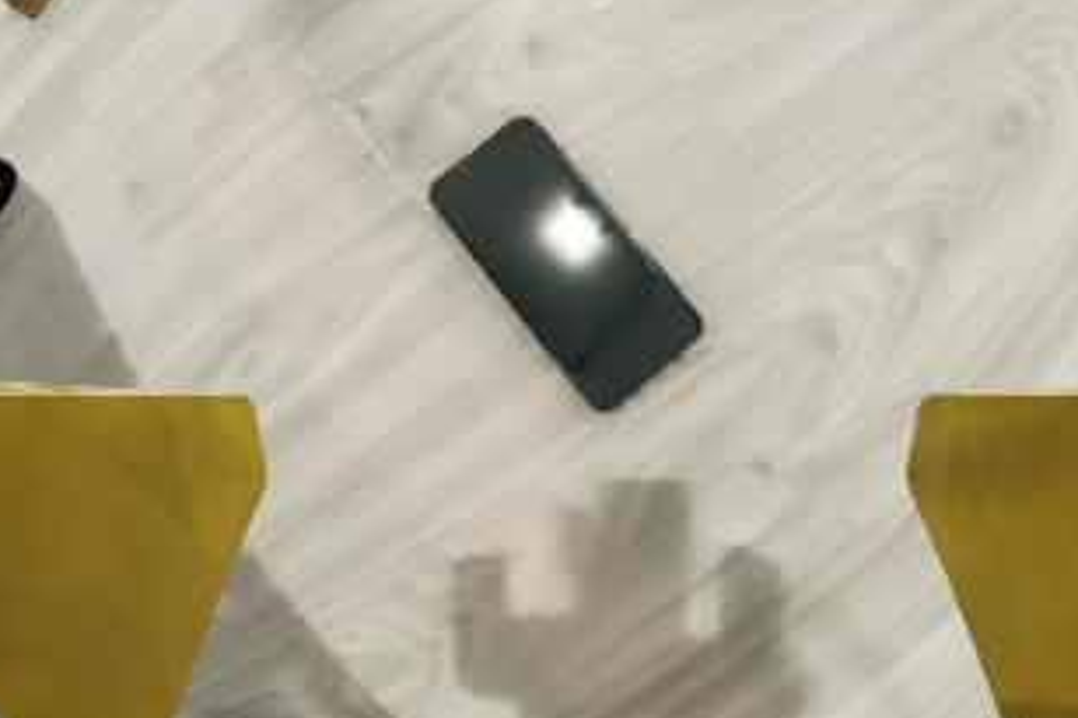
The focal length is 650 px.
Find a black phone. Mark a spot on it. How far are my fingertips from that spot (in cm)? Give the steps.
Where the fingertips would meet: at (587, 450), depth: about 8.4 cm
Black phone: at (645, 316), depth: about 31.3 cm
Ahead = object depth - fingertip depth = 31.3 - 8.4 = 22.9 cm
Right of the fingertips: about 2.9 cm
Down from the fingertips: about -1.0 cm
Distance = sqrt(ahead^2 + right^2 + down^2) = sqrt(22.9^2 + 2.9^2 + (-1.0)^2) = 23.1 cm
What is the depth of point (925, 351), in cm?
31.7
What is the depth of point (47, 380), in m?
0.323
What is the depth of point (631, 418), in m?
0.316
